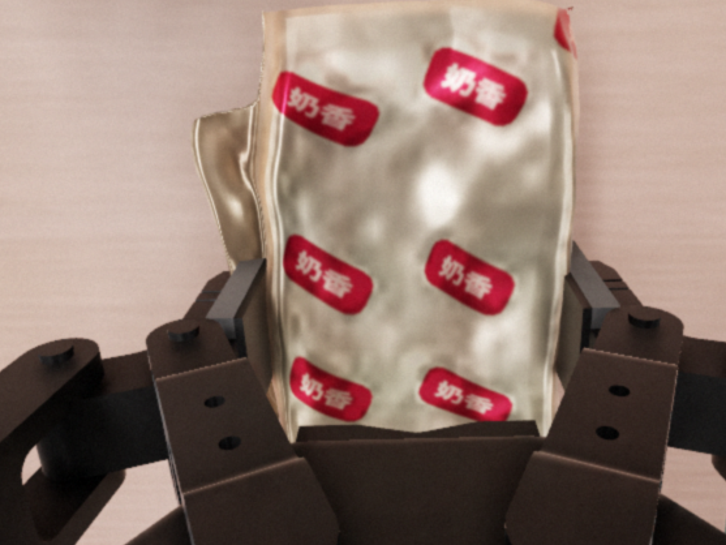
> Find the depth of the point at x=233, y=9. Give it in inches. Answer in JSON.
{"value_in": 6.9}
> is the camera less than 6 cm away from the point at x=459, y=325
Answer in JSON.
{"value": false}
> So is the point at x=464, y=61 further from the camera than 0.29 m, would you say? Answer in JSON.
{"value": false}
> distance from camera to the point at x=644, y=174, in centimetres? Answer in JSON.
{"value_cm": 18.6}
